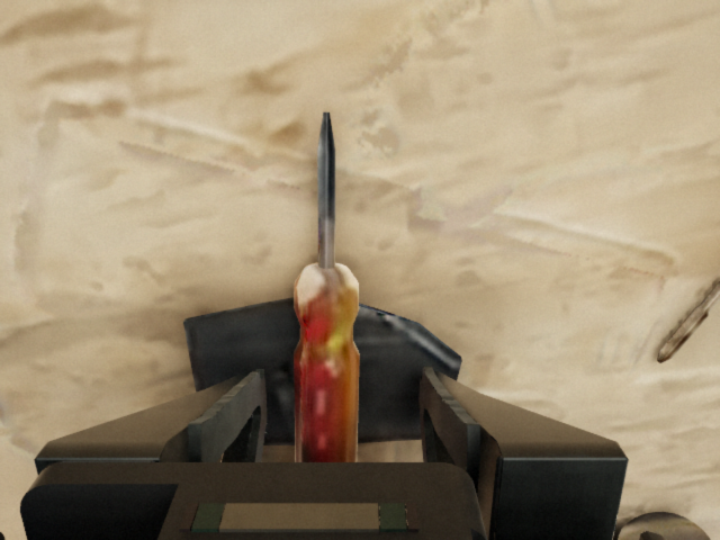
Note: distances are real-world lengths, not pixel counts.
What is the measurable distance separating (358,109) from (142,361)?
9.6cm

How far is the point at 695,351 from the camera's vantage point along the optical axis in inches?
7.49

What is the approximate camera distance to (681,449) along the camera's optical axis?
0.668 feet

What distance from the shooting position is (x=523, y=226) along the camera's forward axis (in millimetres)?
173

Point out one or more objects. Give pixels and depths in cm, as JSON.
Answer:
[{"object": "red screwdriver", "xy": [329, 365], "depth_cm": 16.5}]

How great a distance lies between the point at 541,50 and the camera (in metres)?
0.156

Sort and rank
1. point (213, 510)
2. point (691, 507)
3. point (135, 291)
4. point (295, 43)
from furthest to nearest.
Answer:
point (691, 507), point (135, 291), point (295, 43), point (213, 510)

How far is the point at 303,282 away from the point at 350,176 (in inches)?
1.23

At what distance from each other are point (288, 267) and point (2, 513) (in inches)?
5.01

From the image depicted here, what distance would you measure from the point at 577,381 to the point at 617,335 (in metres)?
0.019

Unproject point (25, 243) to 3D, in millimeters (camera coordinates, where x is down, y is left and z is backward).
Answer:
(-7, 91, -170)

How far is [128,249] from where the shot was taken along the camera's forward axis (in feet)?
0.562

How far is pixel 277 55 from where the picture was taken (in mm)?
154

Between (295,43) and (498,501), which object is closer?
(498,501)

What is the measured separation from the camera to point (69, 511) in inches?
3.83

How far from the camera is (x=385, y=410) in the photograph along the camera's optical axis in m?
0.189

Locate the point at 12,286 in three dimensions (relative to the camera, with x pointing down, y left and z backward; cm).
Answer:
(0.5, 9.6, -17.4)

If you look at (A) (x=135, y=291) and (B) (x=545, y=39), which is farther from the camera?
(A) (x=135, y=291)
